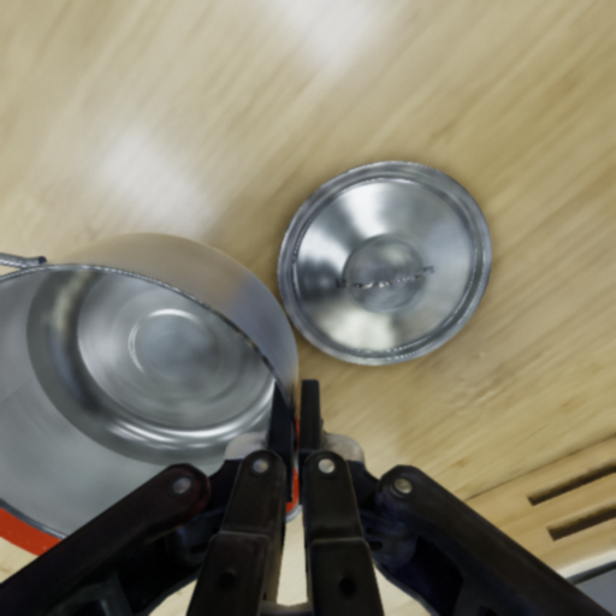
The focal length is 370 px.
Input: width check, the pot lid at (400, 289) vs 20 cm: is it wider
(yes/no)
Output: no
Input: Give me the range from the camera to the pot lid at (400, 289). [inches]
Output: 8.6
